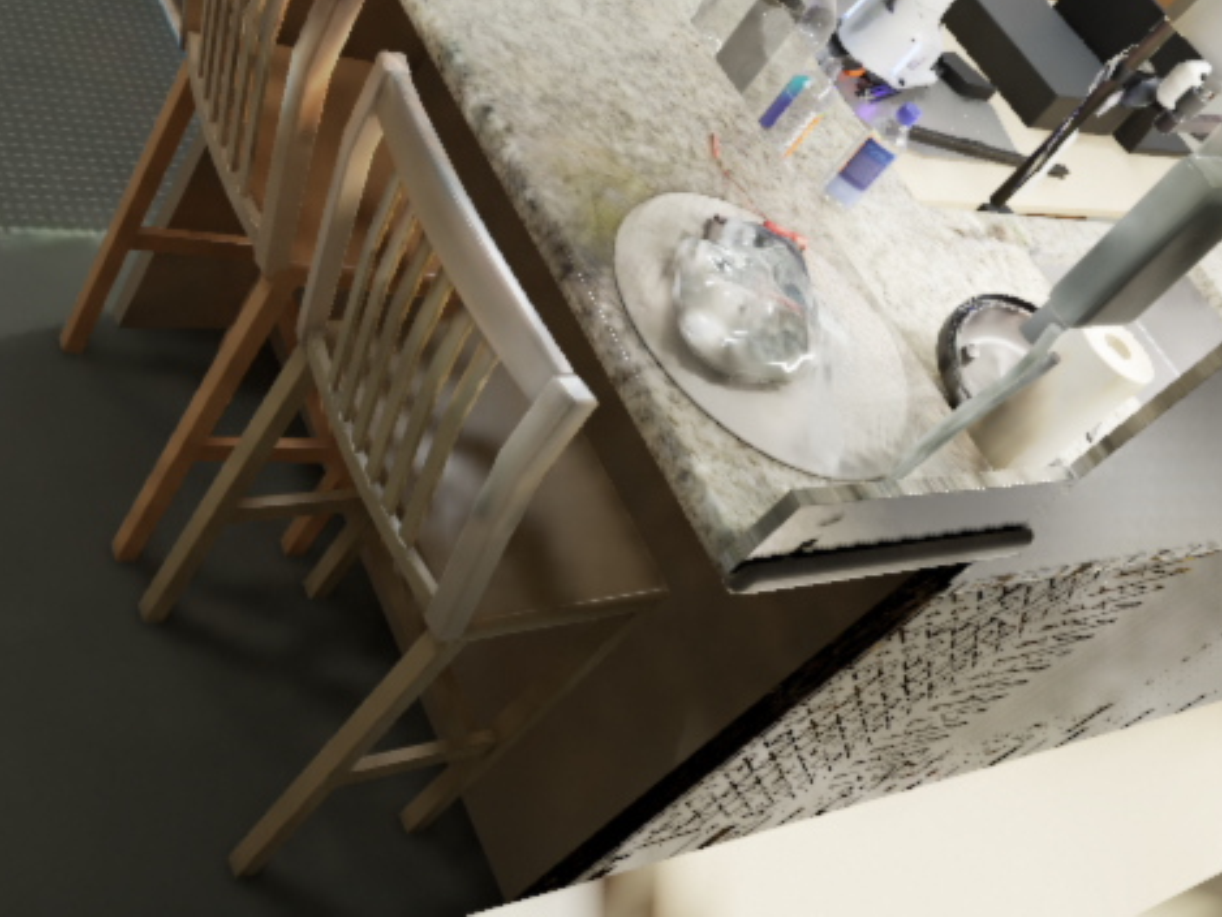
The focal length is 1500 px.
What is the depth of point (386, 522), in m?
1.723
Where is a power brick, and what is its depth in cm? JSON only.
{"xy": [960, 76], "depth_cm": 285.8}
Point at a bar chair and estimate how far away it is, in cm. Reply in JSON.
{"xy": [254, 126], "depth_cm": 185.5}
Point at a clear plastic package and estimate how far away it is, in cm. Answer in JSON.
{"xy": [772, 311], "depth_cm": 169.6}
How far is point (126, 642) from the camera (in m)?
2.310
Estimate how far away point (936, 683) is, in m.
2.324
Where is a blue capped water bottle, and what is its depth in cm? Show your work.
Position in the image: (845, 183)
Opposite edges: (828, 202), (898, 124)
Span in the image = sqrt((898 - 828)^2 + (202 - 124)^2) = 105 px
Actual span: about 15.2 cm
Depth = focal length * actual span / span in the image = 1500 * 15.2 / 105 = 217.1 cm
